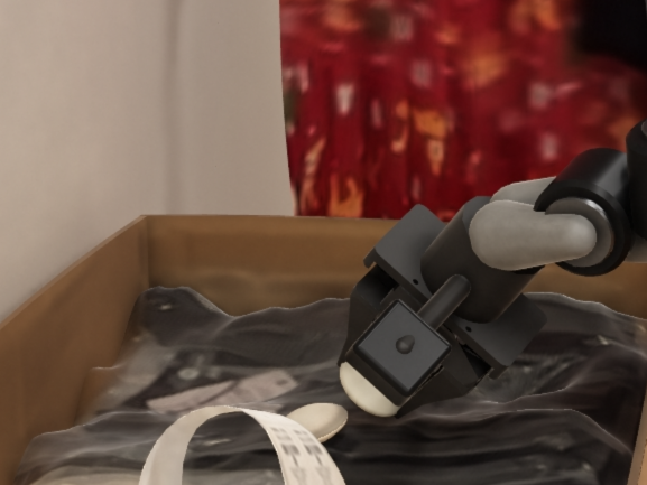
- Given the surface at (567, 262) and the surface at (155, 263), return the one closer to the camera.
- the surface at (567, 262)
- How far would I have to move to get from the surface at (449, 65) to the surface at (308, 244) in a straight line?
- 0.18 m
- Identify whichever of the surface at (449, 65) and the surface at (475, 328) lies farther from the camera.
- the surface at (449, 65)
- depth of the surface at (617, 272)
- 1.76 m
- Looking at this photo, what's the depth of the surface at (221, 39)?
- 2.13 m
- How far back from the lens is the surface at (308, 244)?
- 1.79 m
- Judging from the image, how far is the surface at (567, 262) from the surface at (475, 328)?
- 0.08 m
